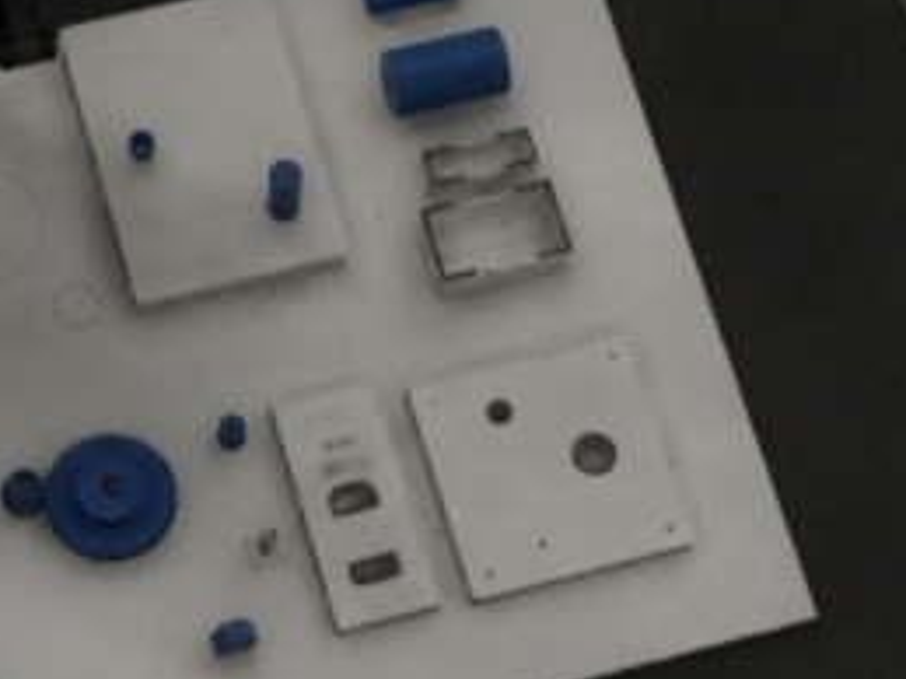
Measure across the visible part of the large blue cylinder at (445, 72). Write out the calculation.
Actual size ≈ 6.3 cm
Edges: (381, 87), (506, 58)
Apparent size = √((506 − 381)² + (87 − 58)²) = 128 px
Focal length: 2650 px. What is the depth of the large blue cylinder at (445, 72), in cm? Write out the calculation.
Distance from the camera = focal length × actual size / apparent size = 2650 × 6.3 / 128 = 130.4 cm
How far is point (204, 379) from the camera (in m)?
1.270
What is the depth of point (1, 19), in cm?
119.6
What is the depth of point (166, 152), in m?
1.285
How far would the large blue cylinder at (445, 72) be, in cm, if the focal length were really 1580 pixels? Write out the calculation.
Distance from the camera = focal length × actual size / apparent size = 1580 × 6.3 / 128 = 77.8 cm
